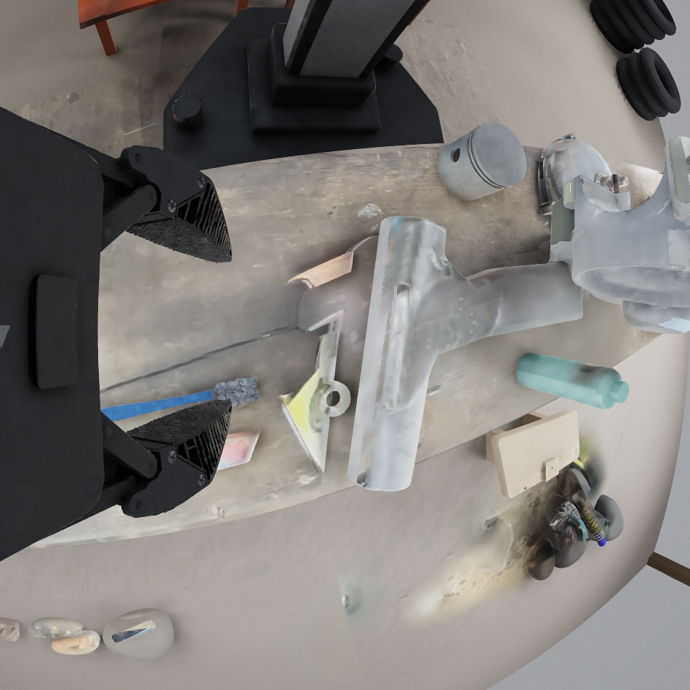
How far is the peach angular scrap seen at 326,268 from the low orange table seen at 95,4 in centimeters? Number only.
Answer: 102.0
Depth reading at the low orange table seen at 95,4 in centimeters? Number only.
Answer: 50.3
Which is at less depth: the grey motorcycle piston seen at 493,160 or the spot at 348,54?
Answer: grey motorcycle piston seen at 493,160
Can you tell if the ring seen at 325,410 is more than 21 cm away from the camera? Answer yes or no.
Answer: yes
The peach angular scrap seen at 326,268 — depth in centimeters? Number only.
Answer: 28.2
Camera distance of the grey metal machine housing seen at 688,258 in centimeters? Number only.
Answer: 15.1
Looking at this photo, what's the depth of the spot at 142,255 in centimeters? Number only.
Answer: 24.0
